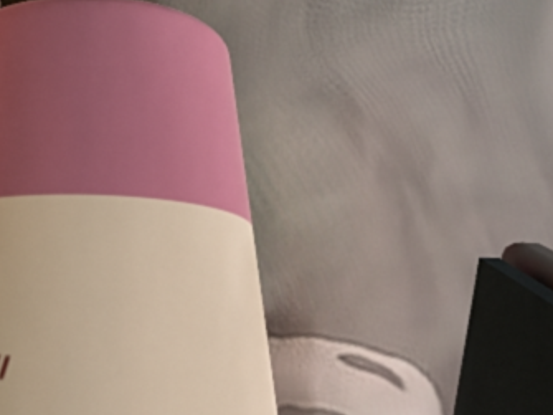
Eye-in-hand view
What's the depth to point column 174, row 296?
Roughly 12.5 centimetres
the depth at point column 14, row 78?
Roughly 12.9 centimetres
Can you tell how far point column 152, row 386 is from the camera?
Roughly 11.8 centimetres
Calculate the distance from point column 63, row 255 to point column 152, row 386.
Roughly 2.5 centimetres
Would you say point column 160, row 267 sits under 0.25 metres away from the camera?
Yes
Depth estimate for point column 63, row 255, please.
Roughly 11.9 centimetres
